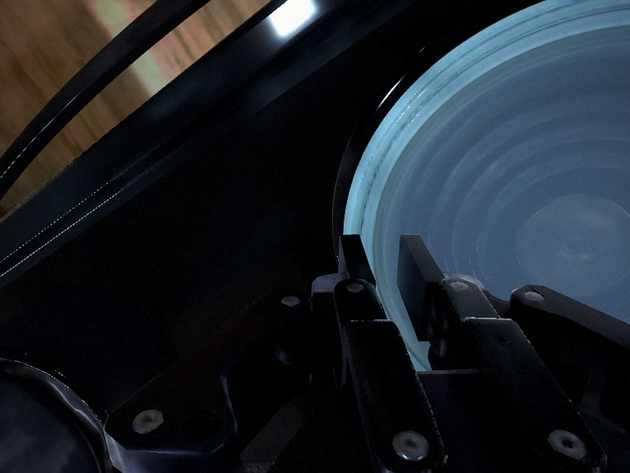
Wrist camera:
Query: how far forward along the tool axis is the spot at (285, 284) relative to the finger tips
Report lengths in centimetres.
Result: 8.8 centimetres
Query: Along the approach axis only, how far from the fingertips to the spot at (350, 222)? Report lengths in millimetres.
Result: 55 millimetres
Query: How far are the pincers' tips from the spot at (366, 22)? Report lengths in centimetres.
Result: 11.3 centimetres
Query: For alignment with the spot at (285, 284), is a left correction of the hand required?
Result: yes
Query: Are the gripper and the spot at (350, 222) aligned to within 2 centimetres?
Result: yes
